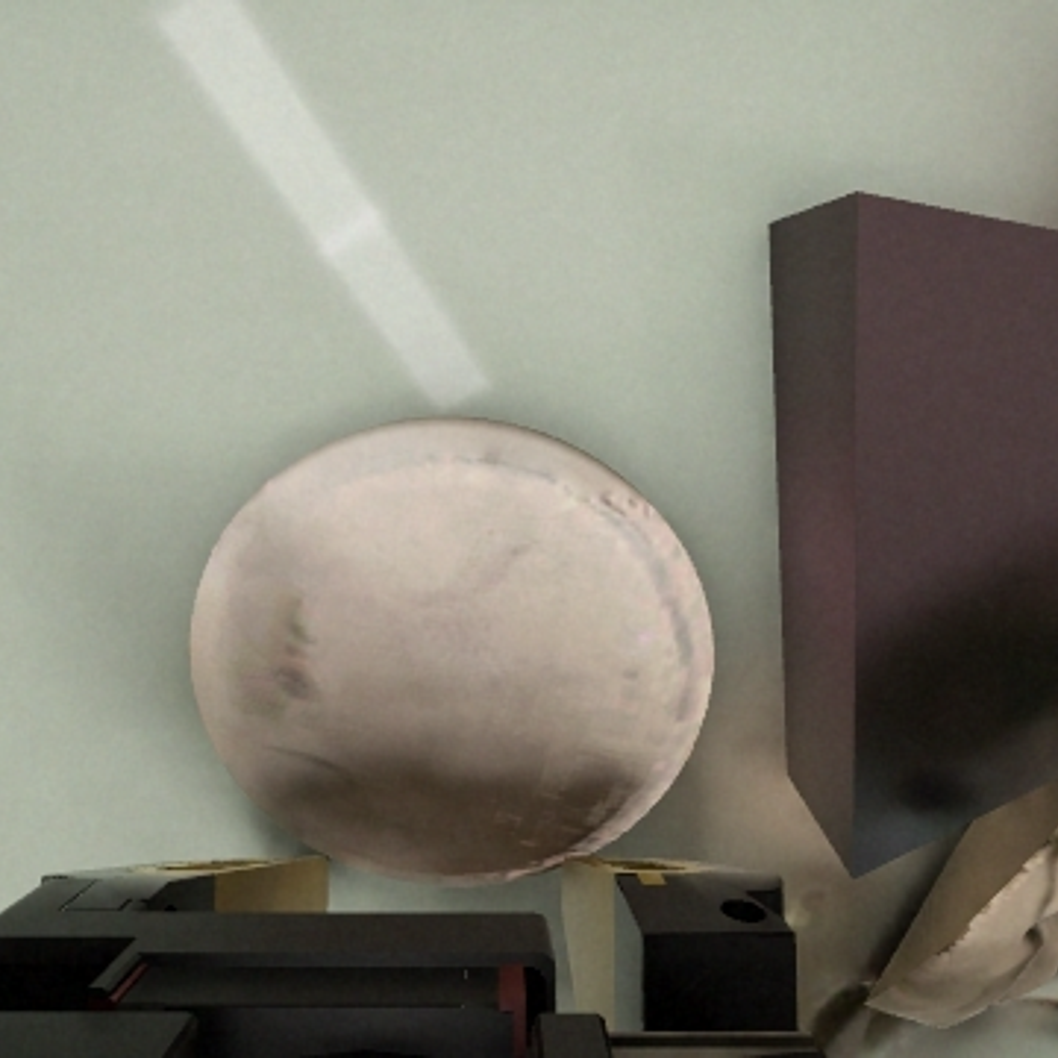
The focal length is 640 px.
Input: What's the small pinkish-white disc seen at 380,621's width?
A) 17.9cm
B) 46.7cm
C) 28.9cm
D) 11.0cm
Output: D
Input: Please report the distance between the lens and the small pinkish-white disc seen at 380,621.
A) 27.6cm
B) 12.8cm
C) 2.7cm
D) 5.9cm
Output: B
